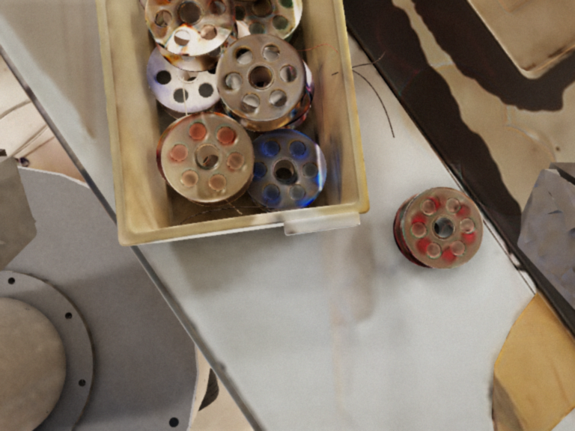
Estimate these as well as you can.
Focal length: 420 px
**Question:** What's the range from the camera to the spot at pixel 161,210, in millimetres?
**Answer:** 129

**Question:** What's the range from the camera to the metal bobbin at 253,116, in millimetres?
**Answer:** 120

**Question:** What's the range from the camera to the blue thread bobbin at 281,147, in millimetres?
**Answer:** 130

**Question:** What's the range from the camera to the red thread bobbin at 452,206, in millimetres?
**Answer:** 135

